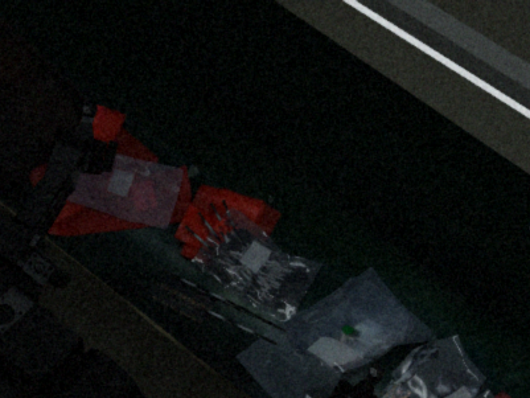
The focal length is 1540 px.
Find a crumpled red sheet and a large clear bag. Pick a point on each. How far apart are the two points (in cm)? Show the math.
Crumpled red sheet: pixel (250, 208), depth: about 333.9 cm
Large clear bag: pixel (321, 339), depth: about 316.6 cm
Difference in the image plane: about 30.9 cm
Depth difference = 333.9 - 316.6 = 17.3 cm
Distance = sqrt(difference in the image plane^2 + depth difference^2) = sqrt(30.9^2 + 17.3^2) = 35.4 cm
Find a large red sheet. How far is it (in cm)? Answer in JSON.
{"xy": [74, 222], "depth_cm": 334.0}
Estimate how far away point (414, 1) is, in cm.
229.3
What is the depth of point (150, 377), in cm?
400.0
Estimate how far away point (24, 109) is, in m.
3.47
